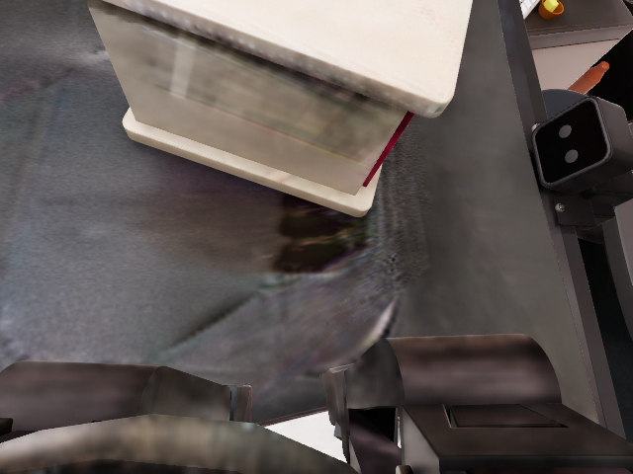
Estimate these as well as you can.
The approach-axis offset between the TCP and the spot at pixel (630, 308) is 236 millimeters.
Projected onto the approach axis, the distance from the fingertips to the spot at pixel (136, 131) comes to 87 millimeters.
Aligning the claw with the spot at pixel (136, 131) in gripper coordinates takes 91 millimeters to the left and 117 millimeters up.
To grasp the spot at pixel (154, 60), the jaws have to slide left.
